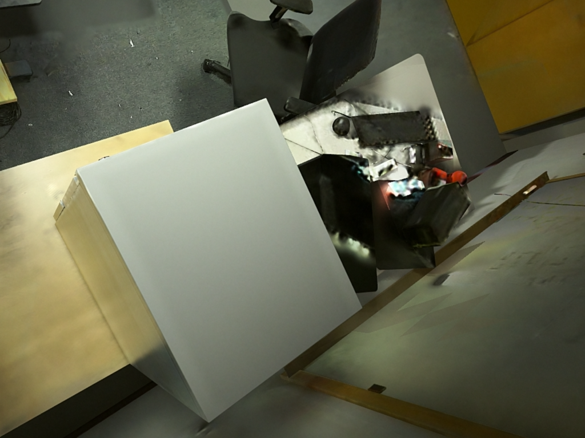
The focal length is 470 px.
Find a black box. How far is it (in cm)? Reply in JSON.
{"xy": [437, 219], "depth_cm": 163.8}
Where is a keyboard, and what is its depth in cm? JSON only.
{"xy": [406, 125], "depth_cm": 226.4}
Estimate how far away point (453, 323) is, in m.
1.47
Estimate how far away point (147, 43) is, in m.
2.44
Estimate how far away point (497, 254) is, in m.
1.85
